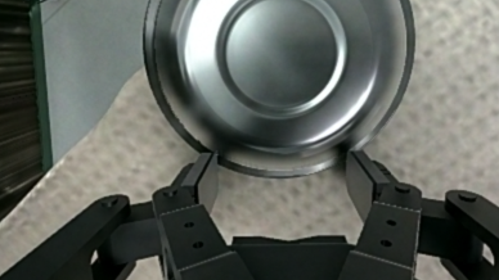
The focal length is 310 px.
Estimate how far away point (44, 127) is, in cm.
82.9
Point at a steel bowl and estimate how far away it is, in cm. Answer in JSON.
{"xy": [329, 48], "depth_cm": 10.1}
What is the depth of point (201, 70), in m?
0.10
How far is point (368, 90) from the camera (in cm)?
10.3
